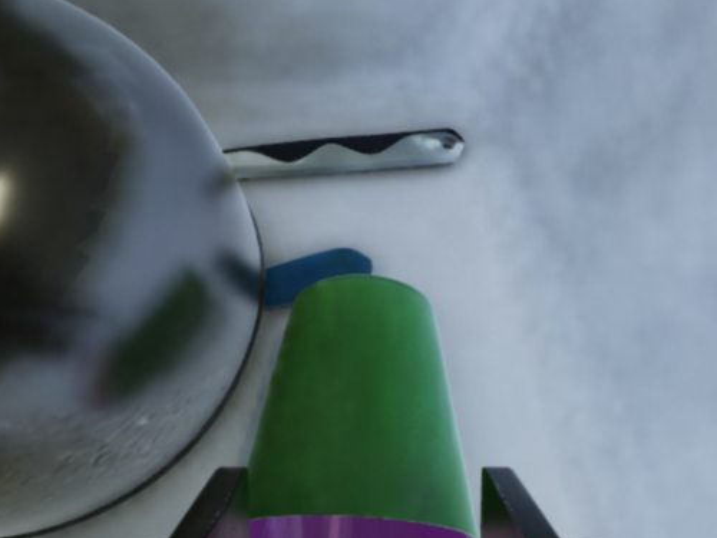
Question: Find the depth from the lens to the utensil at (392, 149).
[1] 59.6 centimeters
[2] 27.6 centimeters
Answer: [2]

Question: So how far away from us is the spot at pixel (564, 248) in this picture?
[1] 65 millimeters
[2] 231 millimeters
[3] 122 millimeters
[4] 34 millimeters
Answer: [2]

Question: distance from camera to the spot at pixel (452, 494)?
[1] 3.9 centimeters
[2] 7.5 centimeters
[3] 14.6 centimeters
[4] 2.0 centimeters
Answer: [3]

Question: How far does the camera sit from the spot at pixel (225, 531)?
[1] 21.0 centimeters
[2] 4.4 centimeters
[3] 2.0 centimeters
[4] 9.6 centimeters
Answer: [4]

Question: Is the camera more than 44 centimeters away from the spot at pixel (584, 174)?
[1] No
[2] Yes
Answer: [1]

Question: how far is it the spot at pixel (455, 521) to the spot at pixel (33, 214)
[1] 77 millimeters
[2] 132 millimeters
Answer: [2]

